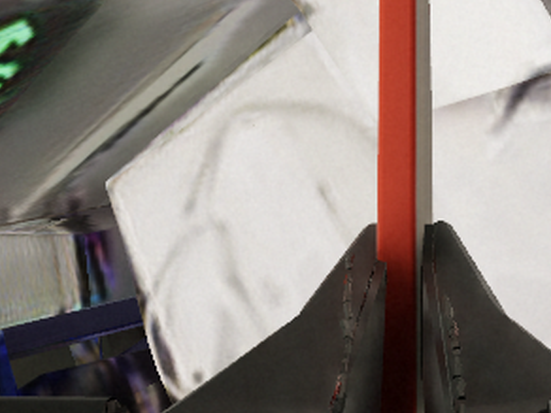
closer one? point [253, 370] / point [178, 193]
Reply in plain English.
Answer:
In the comparison between point [253, 370] and point [178, 193], the closer to the camera is point [253, 370].
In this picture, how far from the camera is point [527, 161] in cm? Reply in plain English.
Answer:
The range from the camera to point [527, 161] is 66.4 centimetres.
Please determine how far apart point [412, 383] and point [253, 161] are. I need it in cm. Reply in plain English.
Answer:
A string stretched from point [412, 383] to point [253, 161] would measure 70.1 centimetres.
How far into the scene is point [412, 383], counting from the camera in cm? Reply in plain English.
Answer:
Point [412, 383] lies at roughly 12.7 centimetres from the camera.
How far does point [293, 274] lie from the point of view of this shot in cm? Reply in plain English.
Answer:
The depth of point [293, 274] is 81.5 centimetres.
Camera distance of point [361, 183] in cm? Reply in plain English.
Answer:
The camera is separated from point [361, 183] by 75.7 centimetres.
